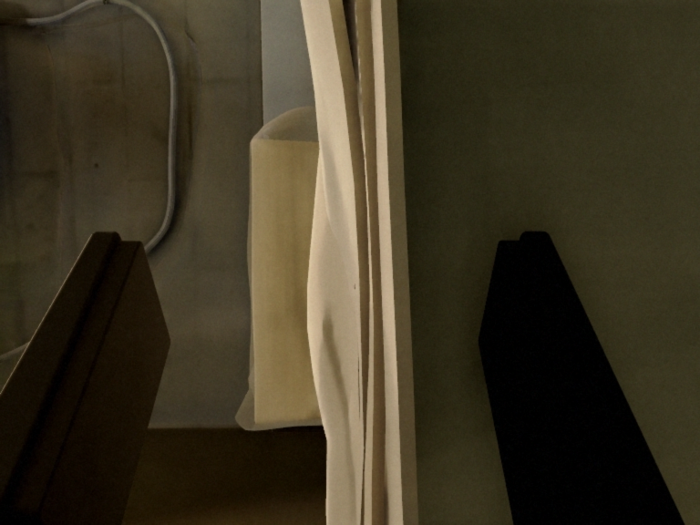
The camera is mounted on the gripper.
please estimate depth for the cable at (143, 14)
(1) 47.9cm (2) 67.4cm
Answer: 2
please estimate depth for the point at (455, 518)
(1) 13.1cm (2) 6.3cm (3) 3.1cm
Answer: 1
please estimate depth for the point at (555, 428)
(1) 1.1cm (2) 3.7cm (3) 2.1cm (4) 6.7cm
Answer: 4
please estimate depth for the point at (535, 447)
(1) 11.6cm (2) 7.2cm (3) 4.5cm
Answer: 2
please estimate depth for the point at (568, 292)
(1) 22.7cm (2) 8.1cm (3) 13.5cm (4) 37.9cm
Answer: 2
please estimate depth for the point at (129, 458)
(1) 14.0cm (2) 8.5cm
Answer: 2
